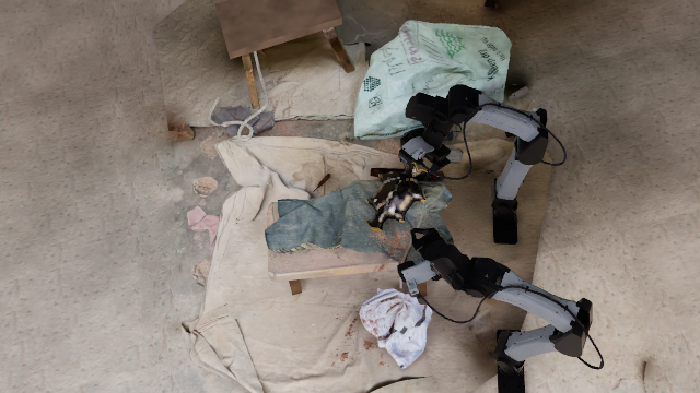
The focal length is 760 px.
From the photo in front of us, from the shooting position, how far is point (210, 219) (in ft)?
7.701

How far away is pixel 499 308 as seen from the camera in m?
2.142

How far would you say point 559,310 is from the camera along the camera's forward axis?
1.660m

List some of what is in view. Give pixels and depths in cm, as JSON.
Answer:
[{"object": "low wooden bench", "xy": [290, 269], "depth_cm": 198.7}, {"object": "flat grey scrap", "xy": [220, 111], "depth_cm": 254.2}, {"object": "shiny black ornament", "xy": [401, 186], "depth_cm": 197.4}, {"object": "flat pink scrap", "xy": [198, 219], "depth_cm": 235.0}, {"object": "white cloth", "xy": [393, 316], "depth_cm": 206.7}]

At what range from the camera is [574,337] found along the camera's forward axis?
165.2cm

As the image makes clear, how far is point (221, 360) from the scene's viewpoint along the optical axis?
2100 millimetres

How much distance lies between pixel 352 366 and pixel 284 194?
0.584 m

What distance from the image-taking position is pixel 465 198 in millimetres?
2335

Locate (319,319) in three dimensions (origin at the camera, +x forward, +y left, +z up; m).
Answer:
(2.158, 0.085, -0.348)

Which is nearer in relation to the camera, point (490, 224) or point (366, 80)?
point (490, 224)

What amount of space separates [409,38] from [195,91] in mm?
754

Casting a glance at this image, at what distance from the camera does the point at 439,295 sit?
2.173 m

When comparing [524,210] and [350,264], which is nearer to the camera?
[350,264]

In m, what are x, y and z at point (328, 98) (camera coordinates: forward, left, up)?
(2.571, 0.072, 0.330)

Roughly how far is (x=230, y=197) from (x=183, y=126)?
35.4 centimetres

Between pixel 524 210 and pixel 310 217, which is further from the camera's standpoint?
pixel 524 210

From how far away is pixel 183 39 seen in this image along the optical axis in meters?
2.747

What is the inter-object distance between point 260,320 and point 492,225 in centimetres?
73.9
